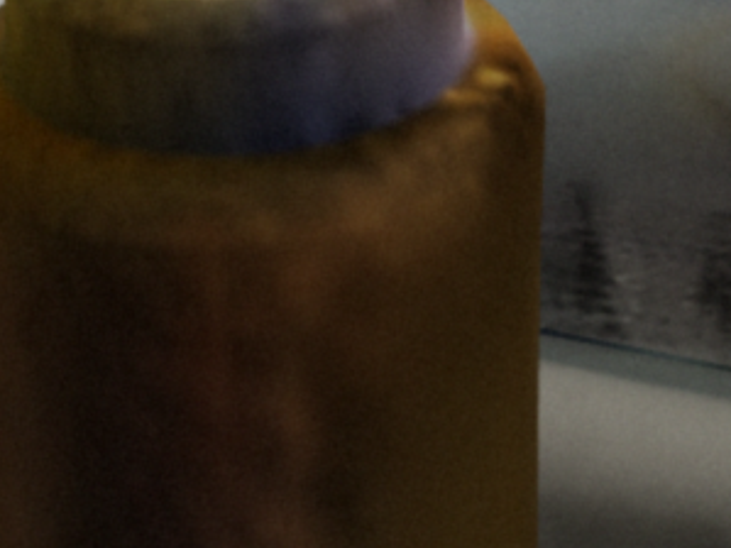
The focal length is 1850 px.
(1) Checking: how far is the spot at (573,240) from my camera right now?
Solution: The depth is 31.8 cm.
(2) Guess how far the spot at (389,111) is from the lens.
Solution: Looks like 11.0 cm.
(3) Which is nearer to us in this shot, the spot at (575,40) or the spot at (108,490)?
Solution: The spot at (108,490) is nearer the lens.
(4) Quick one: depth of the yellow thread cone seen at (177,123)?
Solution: I'd say 10.6 cm.
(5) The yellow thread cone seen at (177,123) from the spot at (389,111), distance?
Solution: About 1.3 cm apart.
